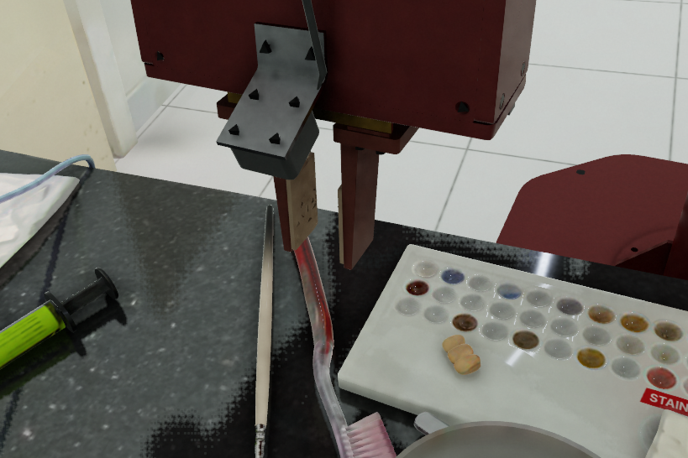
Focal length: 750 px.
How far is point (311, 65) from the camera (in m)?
0.260
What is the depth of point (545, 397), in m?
0.312
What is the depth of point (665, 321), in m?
0.332
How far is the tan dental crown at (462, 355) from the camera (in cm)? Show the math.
Actual size ~ 1.9 cm
Endpoints: (451, 335), (472, 372)
Size in the image = sqrt((472 - 451)**2 + (372 - 335)**2) = 43 px
Depth = focal length * actual size / size in the image = 750 * 1.9 / 43 = 33.1 cm
